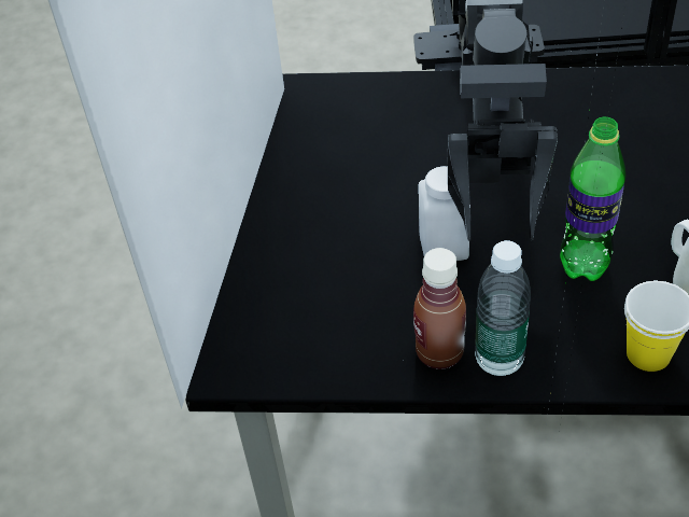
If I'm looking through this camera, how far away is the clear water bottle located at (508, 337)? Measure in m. 1.15
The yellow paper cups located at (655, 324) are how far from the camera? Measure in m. 1.21
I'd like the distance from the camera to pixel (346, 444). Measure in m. 2.04
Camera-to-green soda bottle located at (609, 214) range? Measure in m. 1.20
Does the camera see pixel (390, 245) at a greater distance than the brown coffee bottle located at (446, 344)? Yes
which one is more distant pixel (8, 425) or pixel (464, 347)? pixel (8, 425)
